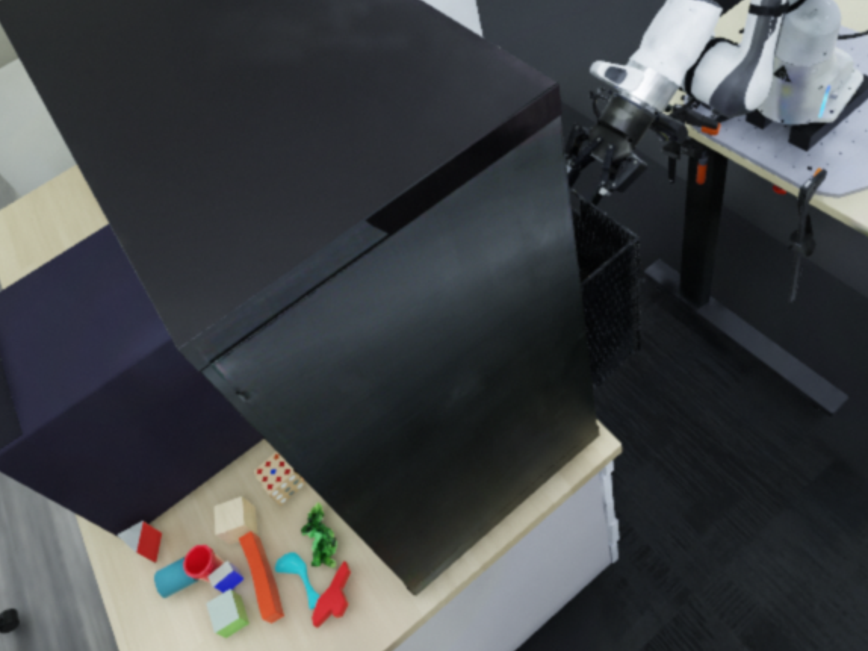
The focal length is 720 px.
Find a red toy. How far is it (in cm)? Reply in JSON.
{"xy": [334, 603], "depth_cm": 111.9}
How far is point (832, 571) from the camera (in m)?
1.744
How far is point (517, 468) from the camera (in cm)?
107.2
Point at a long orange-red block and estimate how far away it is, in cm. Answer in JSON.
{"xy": [265, 607], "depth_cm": 112.4}
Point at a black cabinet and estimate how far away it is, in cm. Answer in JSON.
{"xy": [341, 288], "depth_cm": 61.7}
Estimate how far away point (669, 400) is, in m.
2.103
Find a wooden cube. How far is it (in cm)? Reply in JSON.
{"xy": [238, 518], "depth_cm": 120.6}
